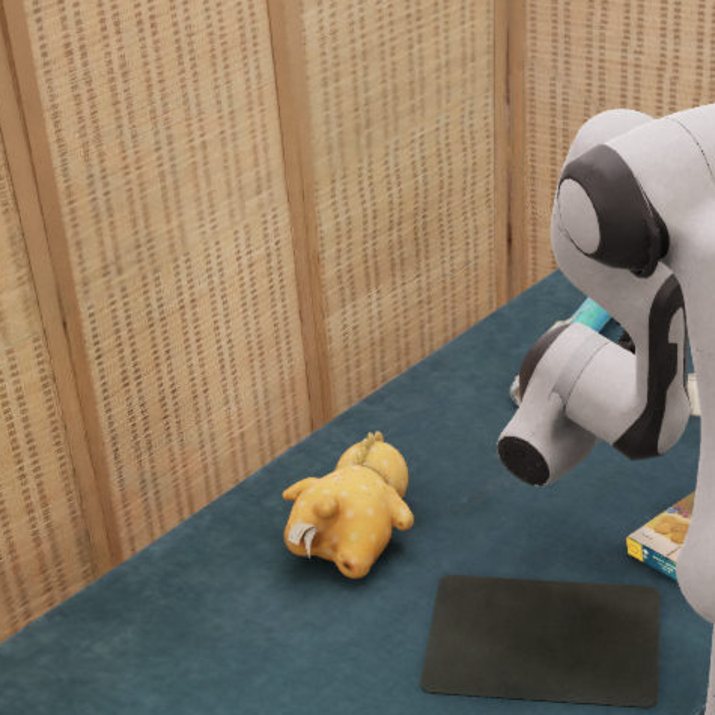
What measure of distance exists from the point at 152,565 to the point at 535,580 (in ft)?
1.555

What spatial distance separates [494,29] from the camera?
273.6cm

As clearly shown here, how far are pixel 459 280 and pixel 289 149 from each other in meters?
0.559

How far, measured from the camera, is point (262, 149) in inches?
94.84

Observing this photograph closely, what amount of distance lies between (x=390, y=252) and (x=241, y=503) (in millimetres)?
742

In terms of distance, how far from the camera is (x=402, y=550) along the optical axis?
6.591ft

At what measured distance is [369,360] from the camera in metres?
2.777

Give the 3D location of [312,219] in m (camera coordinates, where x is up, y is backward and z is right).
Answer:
(0.216, -2.545, -0.070)

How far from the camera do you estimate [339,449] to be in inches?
86.91

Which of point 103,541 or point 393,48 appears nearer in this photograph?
point 103,541

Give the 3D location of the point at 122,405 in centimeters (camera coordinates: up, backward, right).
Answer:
(-6.9, -232.6, -33.6)

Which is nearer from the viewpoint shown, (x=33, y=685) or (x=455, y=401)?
(x=33, y=685)

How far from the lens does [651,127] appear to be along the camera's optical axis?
1394 millimetres

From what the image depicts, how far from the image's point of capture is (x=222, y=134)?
2.331 m

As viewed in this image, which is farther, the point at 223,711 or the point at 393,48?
the point at 393,48

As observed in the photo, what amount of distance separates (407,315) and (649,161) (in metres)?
1.464

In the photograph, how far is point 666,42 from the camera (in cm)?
261.7
